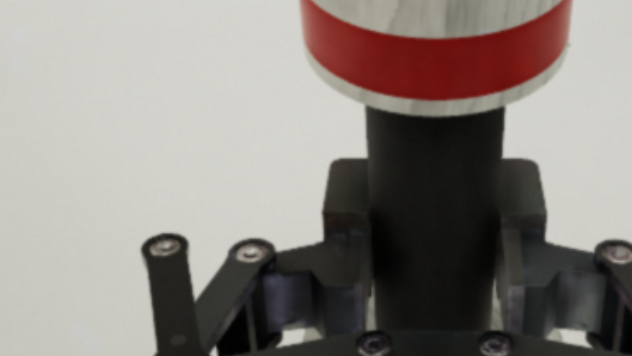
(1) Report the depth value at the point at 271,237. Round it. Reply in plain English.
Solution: The depth is 33 centimetres.
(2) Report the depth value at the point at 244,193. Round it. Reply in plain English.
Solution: The depth is 35 centimetres.
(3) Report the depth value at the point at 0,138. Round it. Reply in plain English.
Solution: The depth is 38 centimetres.
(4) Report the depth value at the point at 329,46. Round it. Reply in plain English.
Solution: The depth is 14 centimetres.
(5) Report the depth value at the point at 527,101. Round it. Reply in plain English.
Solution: The depth is 38 centimetres.
